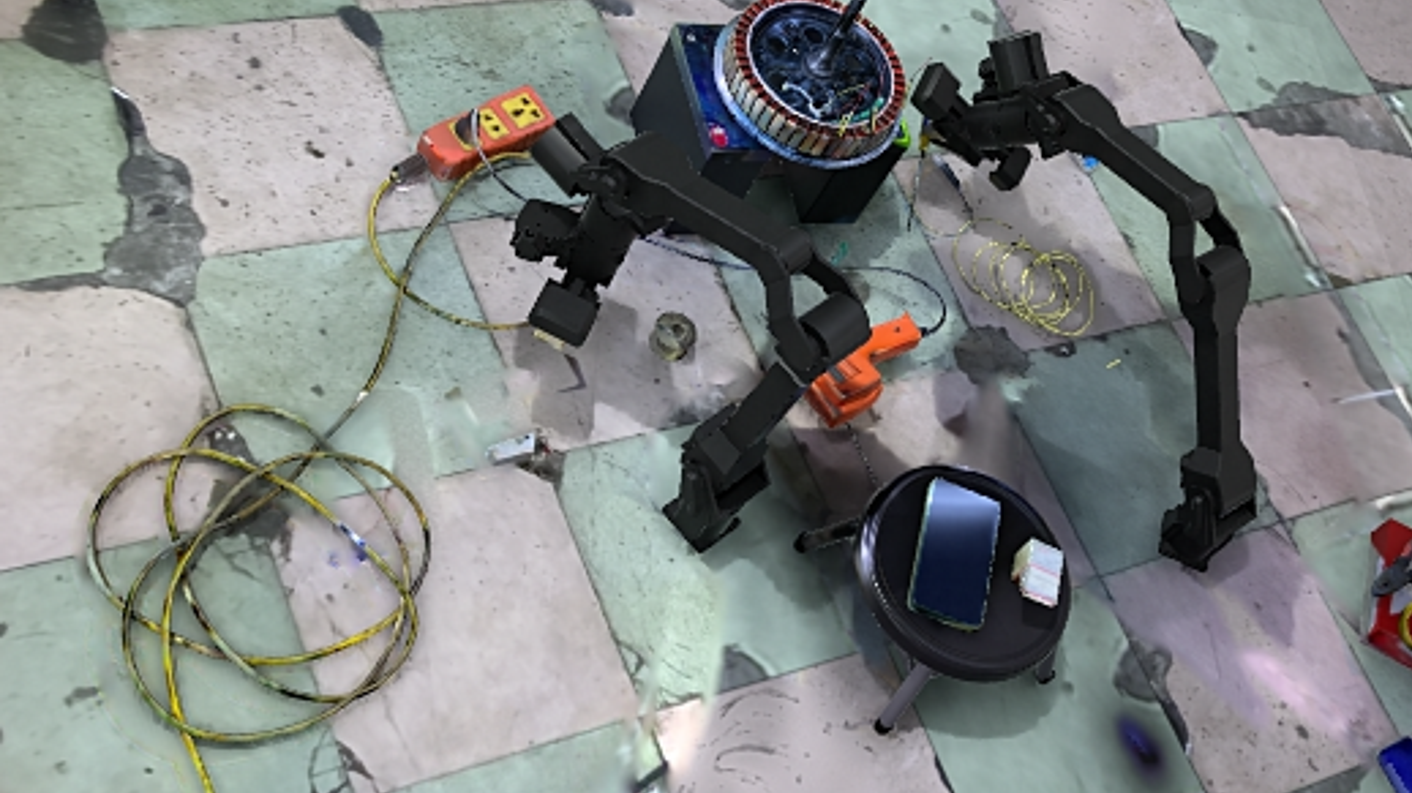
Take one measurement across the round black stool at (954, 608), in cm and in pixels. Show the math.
Physical size ~ 23.9 cm
Opposite edges: (896, 477), (987, 683)
Size in the image = sqrt((987 - 896)**2 + (683 - 477)**2) = 225 px
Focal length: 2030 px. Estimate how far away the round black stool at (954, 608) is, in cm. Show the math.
Distance from the camera = focal length * physical size / size in the image = 2030 * 23.9 / 225 = 215.6 cm
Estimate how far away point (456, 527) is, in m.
2.05
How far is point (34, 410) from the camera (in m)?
1.94
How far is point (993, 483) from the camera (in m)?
2.21
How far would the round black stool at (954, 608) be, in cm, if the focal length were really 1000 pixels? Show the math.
Distance from the camera = focal length * physical size / size in the image = 1000 * 23.9 / 225 = 106.2 cm
